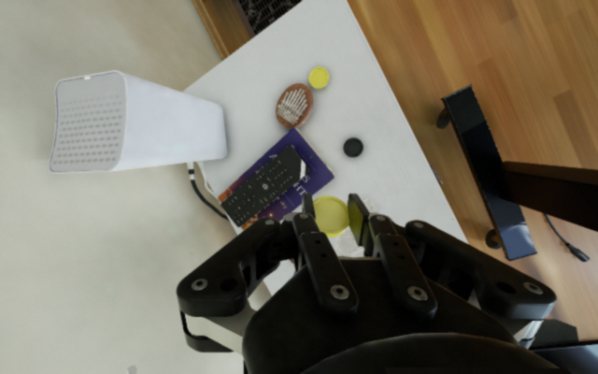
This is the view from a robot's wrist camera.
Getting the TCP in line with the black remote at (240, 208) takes 11.6 cm to the left and 9.4 cm down.
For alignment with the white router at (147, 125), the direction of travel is left.
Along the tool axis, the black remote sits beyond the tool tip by 18.6 cm.
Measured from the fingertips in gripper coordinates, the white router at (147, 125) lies 18.6 cm to the left, 4.7 cm up and 10.3 cm forward.
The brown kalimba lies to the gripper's left.
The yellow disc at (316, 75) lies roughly 27.1 cm from the fingertips.
